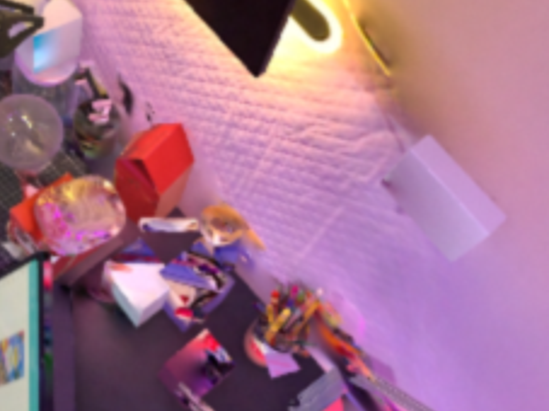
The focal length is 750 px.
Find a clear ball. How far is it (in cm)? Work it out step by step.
Location: (27, 126)
Opposite edges: (22, 94), (22, 169)
Span in the image = 169 - 94 = 75 px
Real span: about 11.5 cm
Depth = focal length * real span / span in the image = 750 * 11.5 / 75 = 115.0 cm
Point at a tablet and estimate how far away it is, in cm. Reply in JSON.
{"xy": [3, 371], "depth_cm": 100.0}
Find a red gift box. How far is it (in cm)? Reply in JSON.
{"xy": [22, 235], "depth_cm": 109.6}
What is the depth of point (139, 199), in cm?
115.7
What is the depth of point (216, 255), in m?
1.146
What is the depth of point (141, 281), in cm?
109.5
